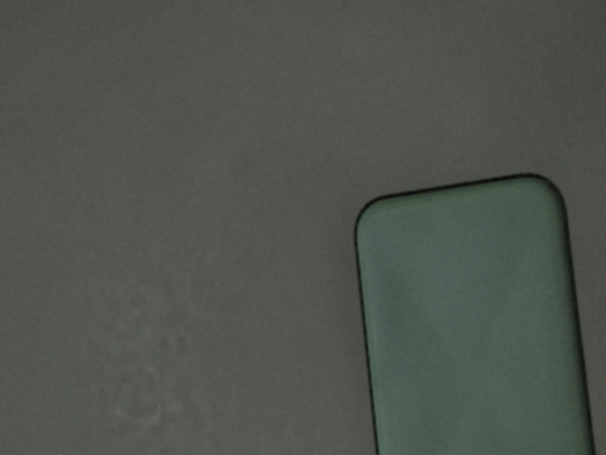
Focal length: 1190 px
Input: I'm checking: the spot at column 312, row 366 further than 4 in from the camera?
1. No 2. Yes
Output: 2
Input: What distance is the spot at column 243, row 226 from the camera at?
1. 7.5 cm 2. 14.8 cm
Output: 2
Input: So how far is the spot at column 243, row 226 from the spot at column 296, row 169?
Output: 1.0 cm
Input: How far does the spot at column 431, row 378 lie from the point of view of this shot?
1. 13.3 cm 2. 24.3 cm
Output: 1
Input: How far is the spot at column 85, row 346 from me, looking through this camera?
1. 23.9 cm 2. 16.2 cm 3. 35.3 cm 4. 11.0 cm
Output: 2
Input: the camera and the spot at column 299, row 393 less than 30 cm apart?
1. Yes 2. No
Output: 1
